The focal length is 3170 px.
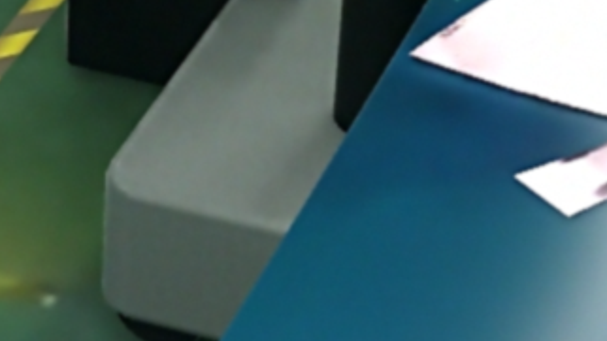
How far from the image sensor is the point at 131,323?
13.329 ft

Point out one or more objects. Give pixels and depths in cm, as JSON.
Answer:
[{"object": "loose white sheet", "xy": [587, 185], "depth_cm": 316.3}]

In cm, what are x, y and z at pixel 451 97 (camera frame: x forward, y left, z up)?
(329.0, -15.4, 7.6)

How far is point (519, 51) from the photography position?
11.027 ft

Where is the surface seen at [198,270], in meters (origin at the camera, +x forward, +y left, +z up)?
(3.959, 0.130, -0.125)

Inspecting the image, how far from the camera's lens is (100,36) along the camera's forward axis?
4.596 m

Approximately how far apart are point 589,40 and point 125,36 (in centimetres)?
132.0

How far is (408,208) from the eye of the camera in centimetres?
311.4

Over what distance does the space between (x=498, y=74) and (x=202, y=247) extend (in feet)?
2.385

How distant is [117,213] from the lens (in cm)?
396.2

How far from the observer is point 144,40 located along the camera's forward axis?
4575mm

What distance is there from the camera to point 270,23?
168.28 inches

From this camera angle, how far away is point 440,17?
3.423 meters
